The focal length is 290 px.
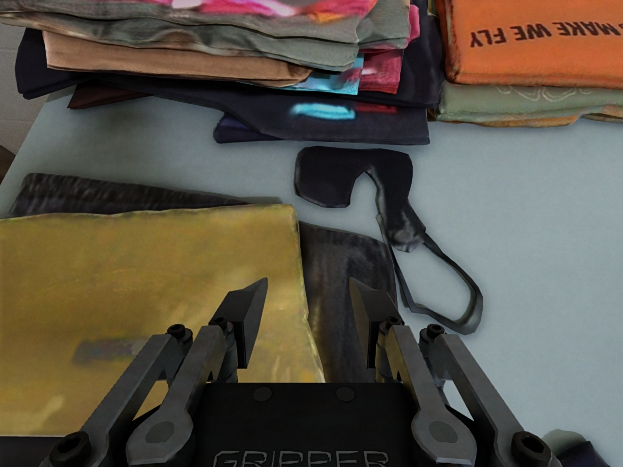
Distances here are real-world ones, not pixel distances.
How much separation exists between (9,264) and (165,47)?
7.36 inches

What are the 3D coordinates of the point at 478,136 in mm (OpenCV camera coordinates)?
(160, -93, 279)

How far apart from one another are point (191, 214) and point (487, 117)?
26.7 cm

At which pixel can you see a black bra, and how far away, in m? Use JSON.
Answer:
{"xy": [335, 171], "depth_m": 0.259}

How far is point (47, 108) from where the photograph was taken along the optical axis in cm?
29.1

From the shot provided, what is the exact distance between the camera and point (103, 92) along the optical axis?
28.2cm

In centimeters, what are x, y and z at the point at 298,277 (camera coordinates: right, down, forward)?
(-0.9, 3.0, 20.0)

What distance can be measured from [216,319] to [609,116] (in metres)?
0.390

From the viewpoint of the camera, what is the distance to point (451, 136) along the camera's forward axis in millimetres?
279

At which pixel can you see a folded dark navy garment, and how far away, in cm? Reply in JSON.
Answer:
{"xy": [335, 116], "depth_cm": 25.4}

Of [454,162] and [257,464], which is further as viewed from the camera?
[454,162]

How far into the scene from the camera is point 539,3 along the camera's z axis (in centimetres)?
26.1

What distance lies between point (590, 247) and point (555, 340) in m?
0.088

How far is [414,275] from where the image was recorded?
0.748ft

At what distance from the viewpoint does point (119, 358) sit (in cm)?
17.9

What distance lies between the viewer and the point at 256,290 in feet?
0.431

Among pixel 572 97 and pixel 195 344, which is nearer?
pixel 195 344

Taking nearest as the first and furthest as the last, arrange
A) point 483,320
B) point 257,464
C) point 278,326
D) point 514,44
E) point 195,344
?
point 257,464 < point 195,344 < point 278,326 < point 483,320 < point 514,44

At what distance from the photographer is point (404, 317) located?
21.6 centimetres
